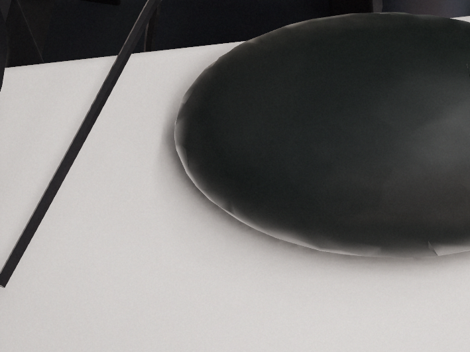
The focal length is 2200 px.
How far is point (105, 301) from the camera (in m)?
0.508
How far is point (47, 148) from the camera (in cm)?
52.2
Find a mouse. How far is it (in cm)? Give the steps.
Location: (398, 132)
Opposite edges: (384, 257), (394, 11)
Span in the image = √((394 - 384)² + (257 - 11)²) = 246 px
Physical span ≈ 5.6 cm
Distance = focal length × physical span / span in the image = 2200 × 5.6 / 246 = 50.1 cm
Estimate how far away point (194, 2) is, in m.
1.270
